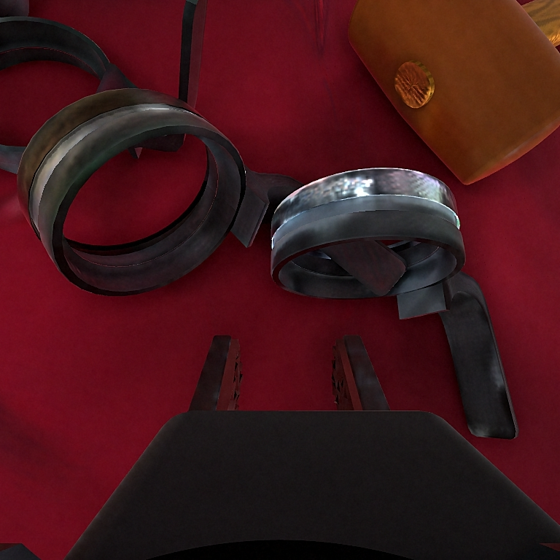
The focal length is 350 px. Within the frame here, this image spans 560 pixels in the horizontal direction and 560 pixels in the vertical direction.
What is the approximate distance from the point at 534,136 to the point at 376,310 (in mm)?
102

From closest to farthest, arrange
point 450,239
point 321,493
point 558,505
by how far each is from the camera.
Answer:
point 321,493 → point 450,239 → point 558,505

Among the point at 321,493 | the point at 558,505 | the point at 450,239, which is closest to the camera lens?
the point at 321,493

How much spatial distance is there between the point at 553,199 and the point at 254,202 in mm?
195

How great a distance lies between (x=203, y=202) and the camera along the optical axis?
0.500ft

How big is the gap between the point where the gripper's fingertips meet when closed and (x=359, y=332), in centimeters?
6.9

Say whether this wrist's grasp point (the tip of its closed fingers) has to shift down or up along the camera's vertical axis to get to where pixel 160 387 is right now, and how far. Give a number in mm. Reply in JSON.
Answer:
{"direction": "down", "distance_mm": 20}

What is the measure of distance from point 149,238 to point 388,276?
0.108 meters

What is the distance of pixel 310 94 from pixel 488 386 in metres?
0.178

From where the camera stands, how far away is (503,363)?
0.578 feet

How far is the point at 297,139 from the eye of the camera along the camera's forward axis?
7.47 inches

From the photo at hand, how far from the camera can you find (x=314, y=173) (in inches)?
7.31

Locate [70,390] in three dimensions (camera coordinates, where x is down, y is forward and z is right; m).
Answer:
(0.044, 0.137, -0.083)

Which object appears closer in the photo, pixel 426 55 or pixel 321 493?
pixel 321 493

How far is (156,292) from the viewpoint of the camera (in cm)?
15.3

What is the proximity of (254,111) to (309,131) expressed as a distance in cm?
3.2

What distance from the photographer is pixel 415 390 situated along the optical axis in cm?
16.4

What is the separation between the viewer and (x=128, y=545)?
0.046 ft

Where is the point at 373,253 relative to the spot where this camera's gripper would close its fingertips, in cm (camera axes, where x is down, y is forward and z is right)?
(-3.6, 4.3, 3.9)

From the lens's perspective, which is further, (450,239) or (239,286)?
(239,286)

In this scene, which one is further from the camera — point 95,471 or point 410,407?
point 410,407

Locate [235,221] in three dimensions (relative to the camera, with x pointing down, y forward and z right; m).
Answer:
(-0.025, 0.148, -0.019)

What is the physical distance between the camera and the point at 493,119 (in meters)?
0.153

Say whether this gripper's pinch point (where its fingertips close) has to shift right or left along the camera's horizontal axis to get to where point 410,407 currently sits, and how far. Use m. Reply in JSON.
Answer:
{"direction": "right", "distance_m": 0.058}

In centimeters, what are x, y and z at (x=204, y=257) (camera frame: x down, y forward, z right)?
(-1.0, 15.1, -3.3)

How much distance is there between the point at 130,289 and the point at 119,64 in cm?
12.8

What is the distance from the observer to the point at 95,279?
123 millimetres
